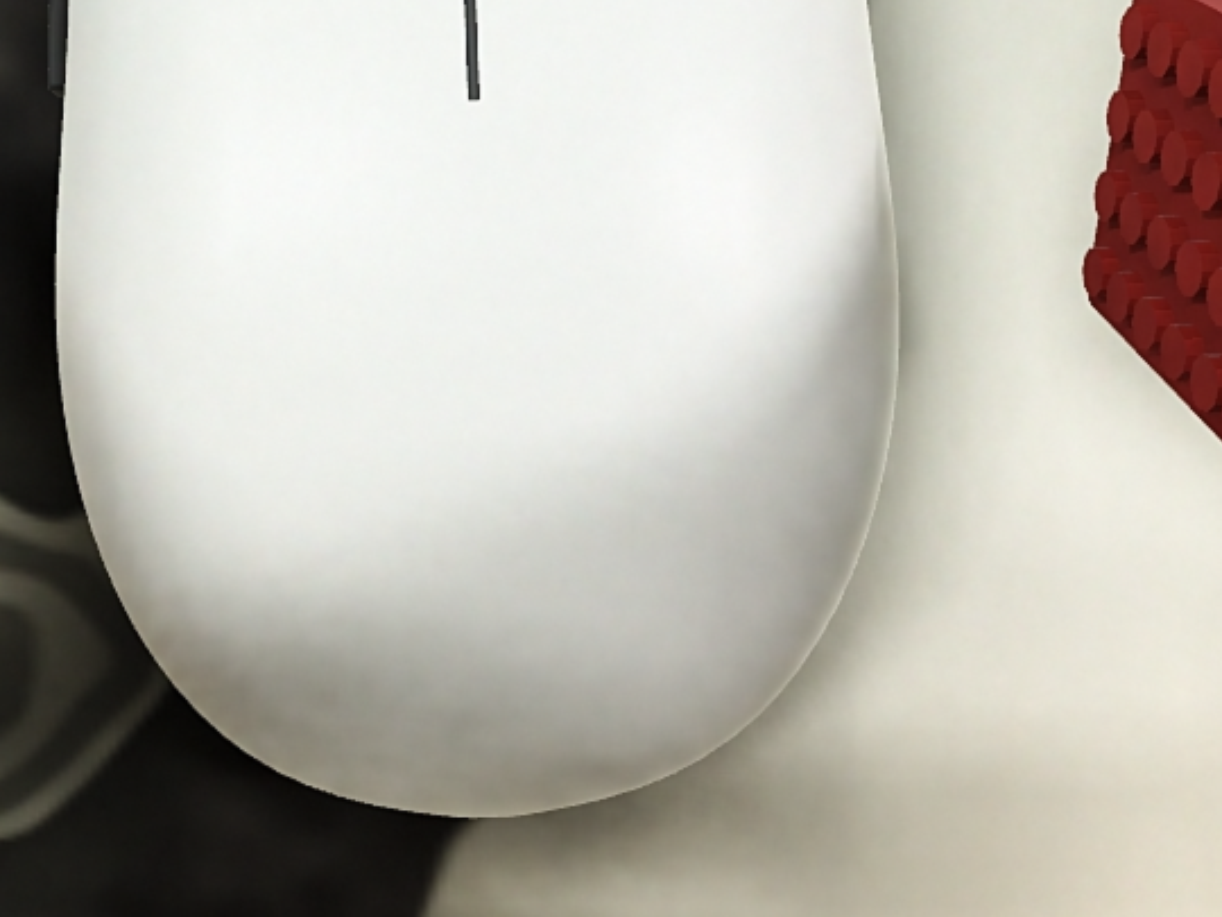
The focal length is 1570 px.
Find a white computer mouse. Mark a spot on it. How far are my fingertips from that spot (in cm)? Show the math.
Where the fingertips would meet: at (449, 117), depth ≈ 10.8 cm
White computer mouse: at (557, 315), depth ≈ 8.9 cm
Forward = object depth - fingertip depth = 8.9 - 10.8 = -1.9 cm
Right of the fingertips ≈ 0.6 cm
Down from the fingertips ≈ 1.4 cm
Straight-line distance = √(forward² + right² + down²) = √((-1.9)² + 0.6² + 1.4²) = 2.4 cm
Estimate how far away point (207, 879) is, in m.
0.125
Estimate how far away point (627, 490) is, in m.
0.091
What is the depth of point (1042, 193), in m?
0.123
